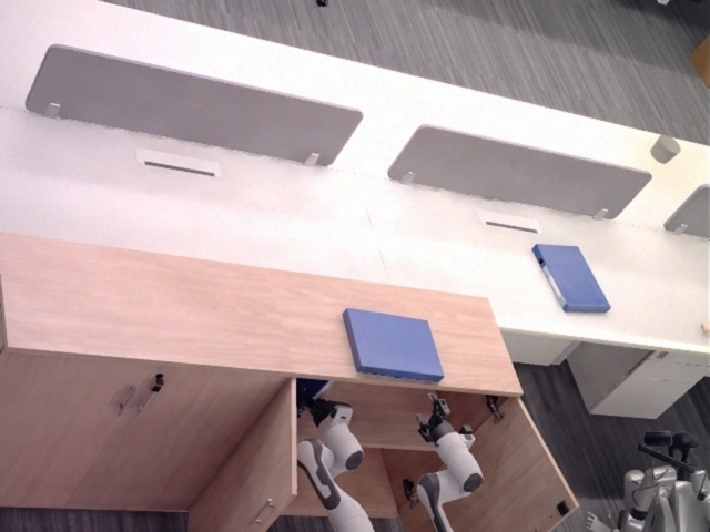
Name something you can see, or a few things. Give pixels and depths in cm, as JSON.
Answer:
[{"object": "cabinet door", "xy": [247, 501], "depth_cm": 403.5}, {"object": "blue folder", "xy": [566, 272], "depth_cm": 522.3}]

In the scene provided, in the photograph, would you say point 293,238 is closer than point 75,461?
No

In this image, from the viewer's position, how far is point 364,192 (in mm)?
4983

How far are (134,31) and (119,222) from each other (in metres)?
1.01

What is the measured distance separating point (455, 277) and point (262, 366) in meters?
1.19

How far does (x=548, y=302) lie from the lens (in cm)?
509.9

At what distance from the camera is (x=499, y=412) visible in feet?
14.86

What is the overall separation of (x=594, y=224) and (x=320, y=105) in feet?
5.02

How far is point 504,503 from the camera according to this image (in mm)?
4527

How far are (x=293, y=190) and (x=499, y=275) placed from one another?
887 millimetres

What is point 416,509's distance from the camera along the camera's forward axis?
489.9 cm

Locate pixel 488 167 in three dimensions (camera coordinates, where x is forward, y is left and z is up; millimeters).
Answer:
(5191, -530, 389)

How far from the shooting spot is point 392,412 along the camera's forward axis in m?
4.69

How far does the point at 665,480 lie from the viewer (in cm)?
518.8

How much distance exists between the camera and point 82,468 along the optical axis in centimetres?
415.0

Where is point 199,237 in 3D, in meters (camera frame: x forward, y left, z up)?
(4.388, 0.522, 0.095)

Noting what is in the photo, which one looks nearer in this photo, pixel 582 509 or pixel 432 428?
pixel 432 428
